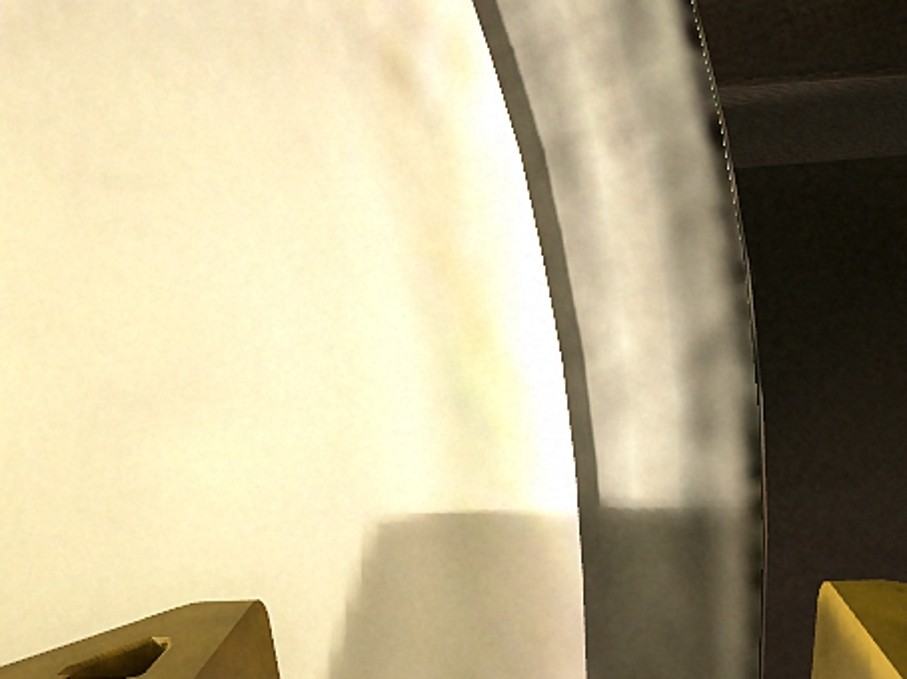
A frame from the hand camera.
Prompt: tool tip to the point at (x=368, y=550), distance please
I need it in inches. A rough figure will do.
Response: 1

